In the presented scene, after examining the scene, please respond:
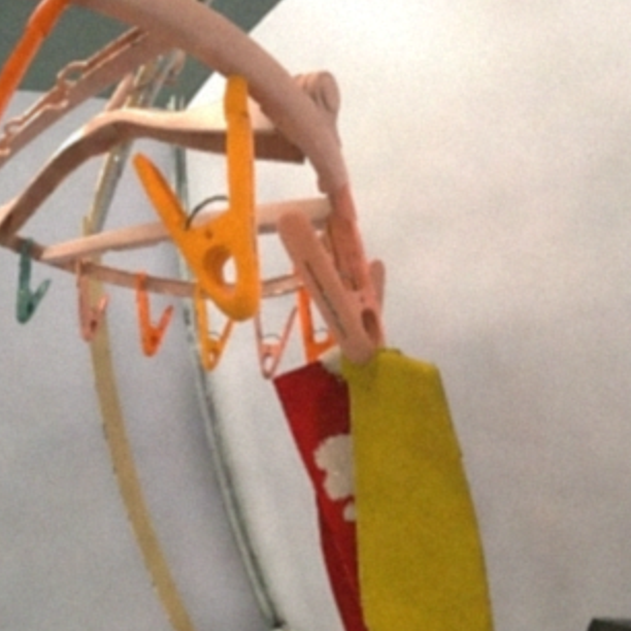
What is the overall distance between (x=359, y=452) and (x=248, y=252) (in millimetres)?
95

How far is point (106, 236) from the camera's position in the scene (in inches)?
10.56

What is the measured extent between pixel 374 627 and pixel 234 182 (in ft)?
0.63

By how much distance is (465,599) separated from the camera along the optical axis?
0.11 metres

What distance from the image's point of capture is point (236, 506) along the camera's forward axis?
55.5cm

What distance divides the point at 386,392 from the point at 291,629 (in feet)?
1.91

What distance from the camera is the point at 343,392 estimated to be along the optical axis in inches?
7.75

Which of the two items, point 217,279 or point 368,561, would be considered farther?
point 368,561

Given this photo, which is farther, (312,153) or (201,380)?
(201,380)

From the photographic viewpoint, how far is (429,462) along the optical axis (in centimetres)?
11.8

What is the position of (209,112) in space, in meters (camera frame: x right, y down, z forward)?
(-0.044, -0.080, 0.144)

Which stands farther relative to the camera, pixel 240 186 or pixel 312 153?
pixel 312 153

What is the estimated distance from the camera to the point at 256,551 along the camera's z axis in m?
0.54

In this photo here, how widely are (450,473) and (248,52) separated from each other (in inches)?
5.36

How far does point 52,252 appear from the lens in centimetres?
31.4

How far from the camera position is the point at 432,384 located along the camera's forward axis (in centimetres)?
10.9

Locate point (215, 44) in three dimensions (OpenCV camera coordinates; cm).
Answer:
(-3.0, -7.2, 9.0)

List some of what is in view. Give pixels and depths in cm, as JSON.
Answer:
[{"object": "pink hanger", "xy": [236, 133], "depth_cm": 9.8}]
